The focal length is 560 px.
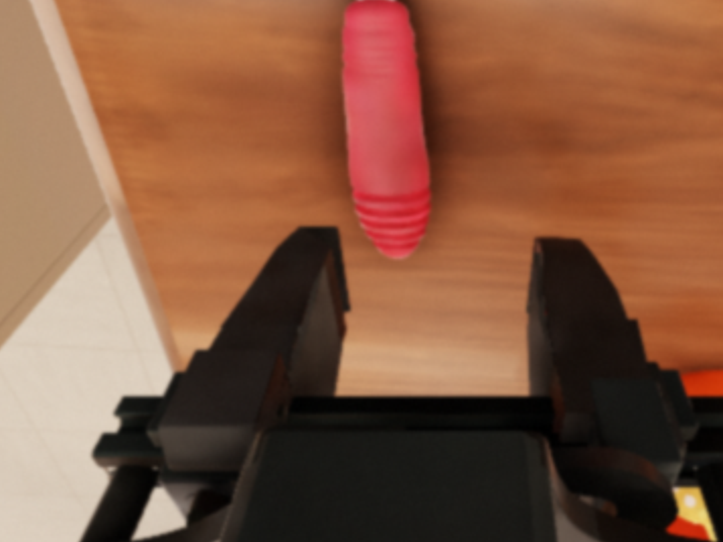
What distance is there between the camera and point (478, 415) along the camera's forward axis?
0.091 m

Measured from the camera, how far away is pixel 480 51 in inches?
5.51

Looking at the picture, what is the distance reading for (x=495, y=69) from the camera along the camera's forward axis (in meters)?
0.143

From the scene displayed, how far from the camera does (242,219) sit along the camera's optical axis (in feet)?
0.627

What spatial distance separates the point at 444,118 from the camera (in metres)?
0.155

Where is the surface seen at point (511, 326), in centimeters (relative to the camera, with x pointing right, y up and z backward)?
(5.7, -2.0, -20.8)

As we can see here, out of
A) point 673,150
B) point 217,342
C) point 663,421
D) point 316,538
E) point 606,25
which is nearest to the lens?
point 316,538

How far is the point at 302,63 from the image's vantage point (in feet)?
0.495

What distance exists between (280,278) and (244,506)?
0.193ft

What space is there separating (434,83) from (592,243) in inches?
3.01

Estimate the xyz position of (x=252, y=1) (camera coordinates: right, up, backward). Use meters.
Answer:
(-0.027, 0.068, -0.142)

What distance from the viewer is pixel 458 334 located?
0.705ft

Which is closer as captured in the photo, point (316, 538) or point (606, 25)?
point (316, 538)

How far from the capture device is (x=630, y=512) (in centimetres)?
7.4

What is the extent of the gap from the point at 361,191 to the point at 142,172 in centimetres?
7.0

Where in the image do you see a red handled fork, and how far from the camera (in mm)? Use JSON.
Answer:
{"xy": [375, 114], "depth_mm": 140}

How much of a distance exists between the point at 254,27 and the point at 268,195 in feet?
0.174

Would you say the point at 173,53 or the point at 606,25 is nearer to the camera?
the point at 606,25
